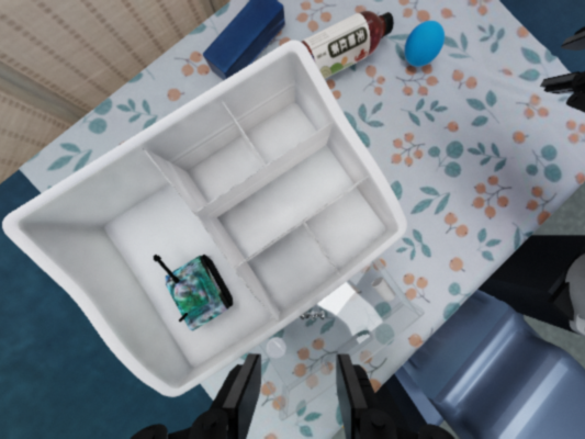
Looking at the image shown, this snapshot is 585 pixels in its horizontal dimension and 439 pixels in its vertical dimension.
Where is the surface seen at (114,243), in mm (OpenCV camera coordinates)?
(-148, 20, 187)

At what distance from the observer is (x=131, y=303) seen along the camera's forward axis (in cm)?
16.4

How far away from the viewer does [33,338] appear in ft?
1.273

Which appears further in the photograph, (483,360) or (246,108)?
(483,360)

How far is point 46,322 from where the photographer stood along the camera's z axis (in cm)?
38.9

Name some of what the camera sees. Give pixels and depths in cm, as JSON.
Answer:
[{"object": "small cylinder", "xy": [383, 288], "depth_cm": 26.3}, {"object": "green toy tank", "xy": [203, 279], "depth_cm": 16.3}, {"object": "white divided tray", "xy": [321, 139], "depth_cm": 16.2}, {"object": "blue ball", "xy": [418, 43], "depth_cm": 33.2}]

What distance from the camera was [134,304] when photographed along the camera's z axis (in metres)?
0.166

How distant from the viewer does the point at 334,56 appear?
337mm

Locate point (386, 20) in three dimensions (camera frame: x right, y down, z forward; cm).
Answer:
(16.8, -34.9, 34.3)

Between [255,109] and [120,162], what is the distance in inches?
3.87

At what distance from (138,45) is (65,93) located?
8.97 inches

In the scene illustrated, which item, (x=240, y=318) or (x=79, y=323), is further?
(x=79, y=323)

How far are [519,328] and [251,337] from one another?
21.53 inches

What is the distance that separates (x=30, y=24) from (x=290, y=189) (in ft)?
2.270

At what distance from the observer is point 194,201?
0.159 metres

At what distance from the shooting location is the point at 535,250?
407mm

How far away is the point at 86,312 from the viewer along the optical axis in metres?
0.142

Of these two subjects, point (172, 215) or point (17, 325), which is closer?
point (172, 215)
